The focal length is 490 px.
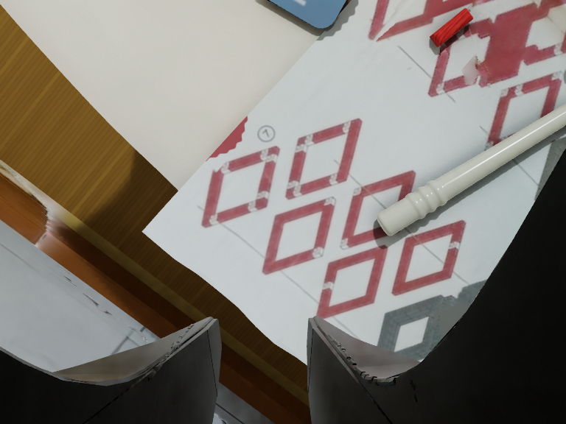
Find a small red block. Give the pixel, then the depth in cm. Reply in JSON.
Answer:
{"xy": [436, 37], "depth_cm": 27.3}

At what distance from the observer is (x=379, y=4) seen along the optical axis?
10.89 inches

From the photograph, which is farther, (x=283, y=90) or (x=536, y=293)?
(x=283, y=90)

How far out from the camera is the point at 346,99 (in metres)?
0.28

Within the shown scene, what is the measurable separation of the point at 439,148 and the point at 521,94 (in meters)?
0.06

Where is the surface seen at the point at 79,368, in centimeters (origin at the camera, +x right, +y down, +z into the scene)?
(-2.8, 2.1, 6.7)

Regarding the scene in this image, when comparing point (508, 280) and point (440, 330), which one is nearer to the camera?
point (508, 280)

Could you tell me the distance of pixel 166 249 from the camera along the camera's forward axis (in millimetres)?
296

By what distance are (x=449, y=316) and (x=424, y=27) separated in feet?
0.56

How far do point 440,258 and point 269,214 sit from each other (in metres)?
0.11

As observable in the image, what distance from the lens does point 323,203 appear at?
291 mm

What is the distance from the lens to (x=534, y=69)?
0.28m

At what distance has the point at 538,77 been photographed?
28.2 centimetres

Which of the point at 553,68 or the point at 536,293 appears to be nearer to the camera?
the point at 536,293

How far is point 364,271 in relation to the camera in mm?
297

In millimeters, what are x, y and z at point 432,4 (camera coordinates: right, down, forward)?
(84, -116, 277)

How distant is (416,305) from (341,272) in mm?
50

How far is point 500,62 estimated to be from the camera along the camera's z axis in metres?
0.28
